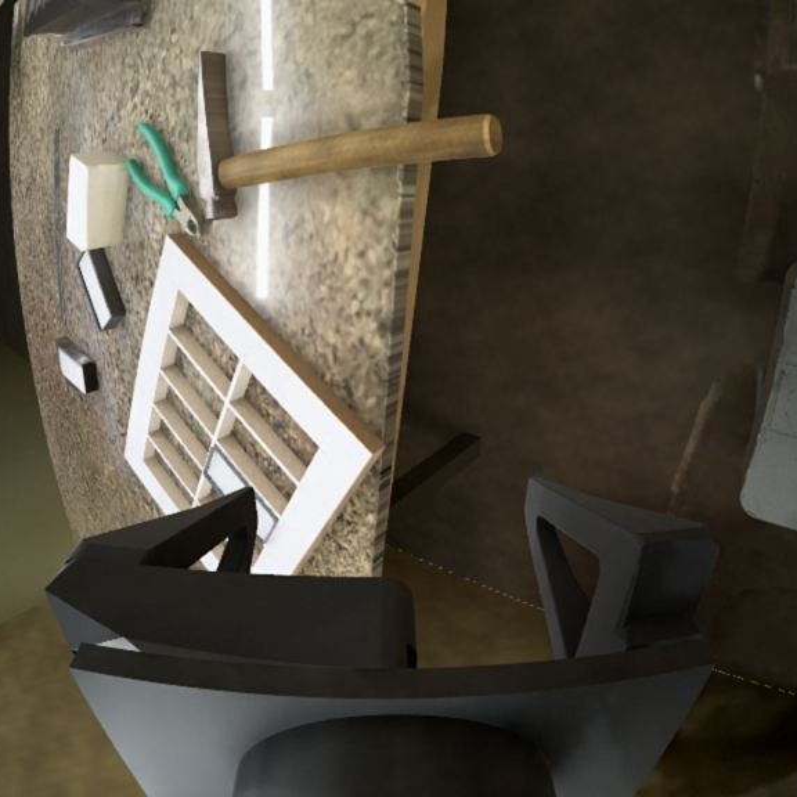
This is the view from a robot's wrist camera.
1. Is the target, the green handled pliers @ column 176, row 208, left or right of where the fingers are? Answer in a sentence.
From the hand's current position, the green handled pliers @ column 176, row 208 is to the left.
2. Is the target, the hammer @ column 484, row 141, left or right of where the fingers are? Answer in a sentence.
From the hand's current position, the hammer @ column 484, row 141 is to the right.
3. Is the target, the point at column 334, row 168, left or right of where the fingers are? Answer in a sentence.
From the hand's current position, the point at column 334, row 168 is to the left.
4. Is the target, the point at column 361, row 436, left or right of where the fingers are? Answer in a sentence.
From the hand's current position, the point at column 361, row 436 is to the left.
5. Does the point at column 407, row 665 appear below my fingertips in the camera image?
Yes.
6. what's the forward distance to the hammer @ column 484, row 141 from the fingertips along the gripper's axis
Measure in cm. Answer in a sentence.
Depth-wise, along the approach, the hammer @ column 484, row 141 lies in front of the fingers by 16.5 cm.
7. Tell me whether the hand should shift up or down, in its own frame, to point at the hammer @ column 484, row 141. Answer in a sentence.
In the gripper frame, pointing straight at the hammer @ column 484, row 141 requires the gripper to move up.
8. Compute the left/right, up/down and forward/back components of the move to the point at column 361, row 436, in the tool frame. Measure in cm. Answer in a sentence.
The hand-frame displacement from the fingertips to the point at column 361, row 436 is 2.1 cm left, 8.8 cm down and 22.5 cm forward.
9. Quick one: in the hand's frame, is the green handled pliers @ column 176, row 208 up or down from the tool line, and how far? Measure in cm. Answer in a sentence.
For the arm to point straight at the green handled pliers @ column 176, row 208, its up/down shift in the gripper's own frame is 8.4 cm up.
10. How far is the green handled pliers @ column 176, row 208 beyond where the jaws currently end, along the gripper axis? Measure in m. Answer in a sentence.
The gripper's remaining advance to be level with the green handled pliers @ column 176, row 208 is 0.362 m.
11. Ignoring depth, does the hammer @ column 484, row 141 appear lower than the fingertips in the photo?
No.
